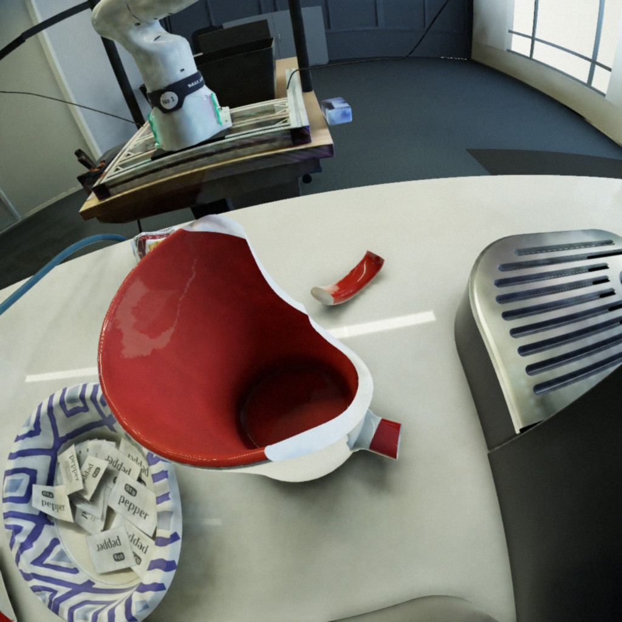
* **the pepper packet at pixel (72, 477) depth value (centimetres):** 14
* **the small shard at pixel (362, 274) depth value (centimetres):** 22
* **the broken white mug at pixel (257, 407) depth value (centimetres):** 17
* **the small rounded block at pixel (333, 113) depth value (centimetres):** 57
